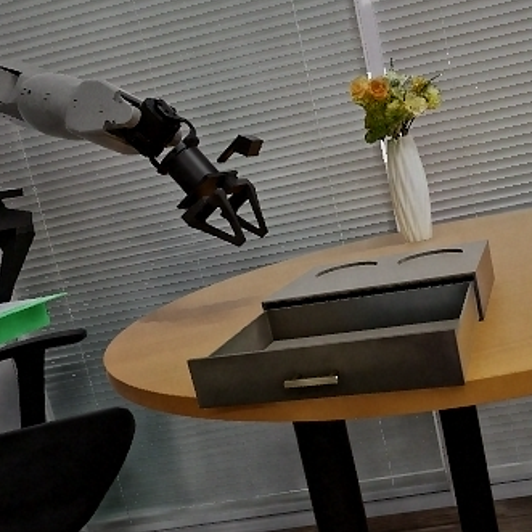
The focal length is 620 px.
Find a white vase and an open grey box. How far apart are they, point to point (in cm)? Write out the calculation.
White vase: at (407, 174), depth ~ 122.1 cm
Open grey box: at (376, 347), depth ~ 48.7 cm
Offset across the image ~ 26.6 cm
Depth offset = 122.1 - 48.7 = 73.4 cm
Distance = sqrt(offset across the image**2 + depth offset**2) = sqrt(26.6**2 + 73.4**2) = 78.1 cm
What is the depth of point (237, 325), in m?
0.846
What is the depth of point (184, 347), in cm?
78.2
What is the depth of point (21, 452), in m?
1.408
